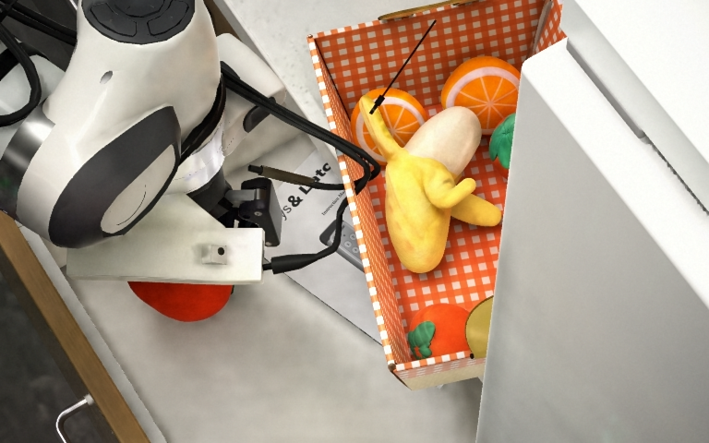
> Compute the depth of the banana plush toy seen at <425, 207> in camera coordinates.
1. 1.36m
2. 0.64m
1.
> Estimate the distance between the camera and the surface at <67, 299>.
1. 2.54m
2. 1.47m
2.
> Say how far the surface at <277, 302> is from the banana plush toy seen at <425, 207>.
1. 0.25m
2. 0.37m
1.
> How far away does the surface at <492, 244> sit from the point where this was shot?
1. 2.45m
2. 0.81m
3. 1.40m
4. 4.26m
3.
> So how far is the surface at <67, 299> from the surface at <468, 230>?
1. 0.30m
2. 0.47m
1.
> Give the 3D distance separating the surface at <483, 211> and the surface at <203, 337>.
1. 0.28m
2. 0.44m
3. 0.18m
1.
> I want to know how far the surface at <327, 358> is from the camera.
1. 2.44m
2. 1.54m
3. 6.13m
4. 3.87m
2.
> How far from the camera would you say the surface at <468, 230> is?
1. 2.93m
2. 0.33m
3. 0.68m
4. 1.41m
4.
